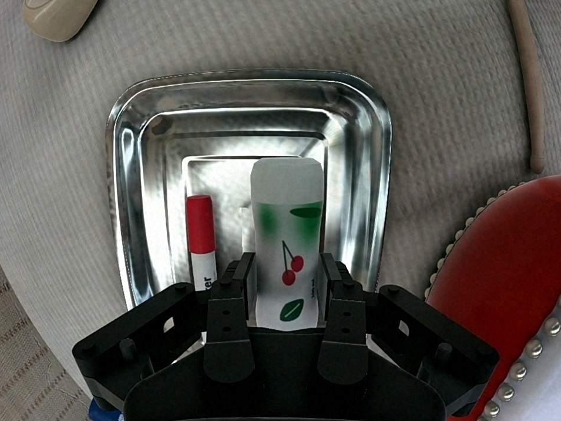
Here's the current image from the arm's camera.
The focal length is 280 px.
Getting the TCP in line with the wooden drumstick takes 0.194 metres right and 0.186 metres up.
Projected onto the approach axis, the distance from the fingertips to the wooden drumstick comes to 0.029 metres.
